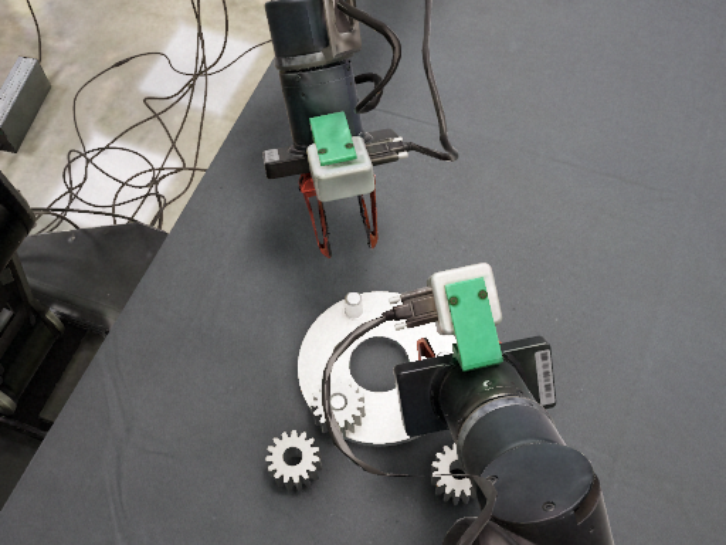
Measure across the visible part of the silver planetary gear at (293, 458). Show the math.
Physical span ≈ 4.4 cm
Opposite edges: (284, 431), (302, 484)
Span in pixels = sqrt((302 - 284)^2 + (484 - 431)^2) = 56 px
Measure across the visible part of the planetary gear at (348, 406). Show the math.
Physical span ≈ 4.2 cm
Opposite edges: (344, 382), (354, 434)
Span in pixels = sqrt((354 - 344)^2 + (434 - 382)^2) = 53 px
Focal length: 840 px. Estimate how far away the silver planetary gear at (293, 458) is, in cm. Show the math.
Depth = focal length * physical span / span in pixels = 840 * 4.4 / 56 = 66.0 cm
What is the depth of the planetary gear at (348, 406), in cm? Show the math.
Depth = focal length * physical span / span in pixels = 840 * 4.2 / 53 = 66.6 cm
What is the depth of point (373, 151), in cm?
60.5
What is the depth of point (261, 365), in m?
0.715
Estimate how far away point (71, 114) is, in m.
2.027
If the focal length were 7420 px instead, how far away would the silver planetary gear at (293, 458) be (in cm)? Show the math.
Depth = focal length * physical span / span in pixels = 7420 * 4.4 / 56 = 583.0 cm
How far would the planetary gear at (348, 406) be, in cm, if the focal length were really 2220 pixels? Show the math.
Depth = focal length * physical span / span in pixels = 2220 * 4.2 / 53 = 175.9 cm
